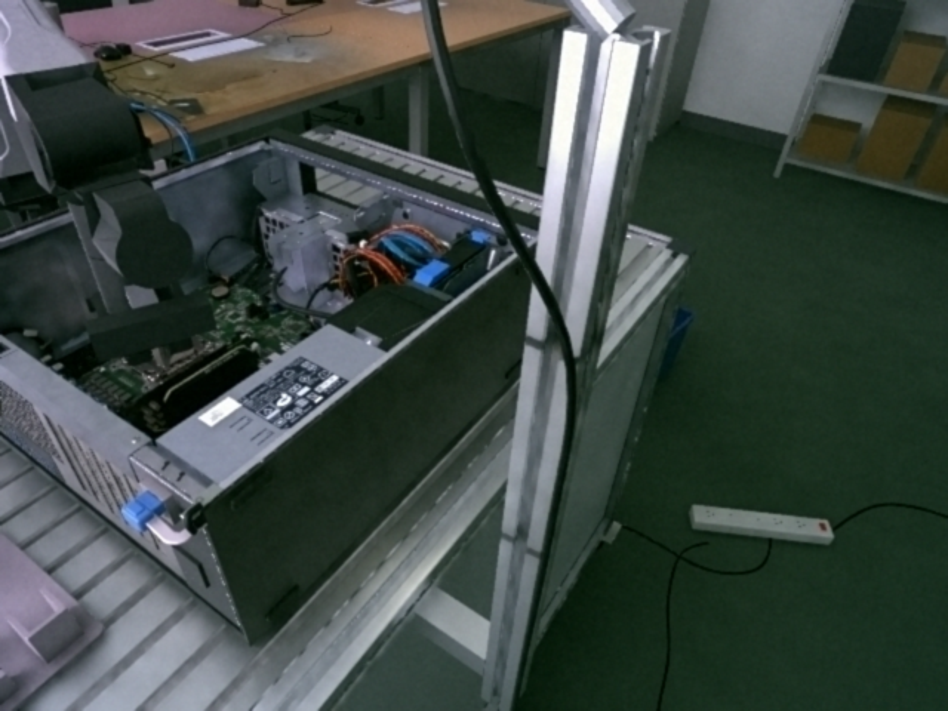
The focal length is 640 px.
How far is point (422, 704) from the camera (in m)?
0.76
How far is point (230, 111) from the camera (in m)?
1.61
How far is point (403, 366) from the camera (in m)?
0.52
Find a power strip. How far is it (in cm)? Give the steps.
Position in the image: (778, 529)
Edge pixels: (690, 516), (832, 532)
Span in pixels = √((832 - 690)² + (532 - 516)²) = 143 px
Actual span ≈ 34.7 cm
Distance = focal length · actual span / span in pixels = 640 · 34.7 / 143 = 155.3 cm
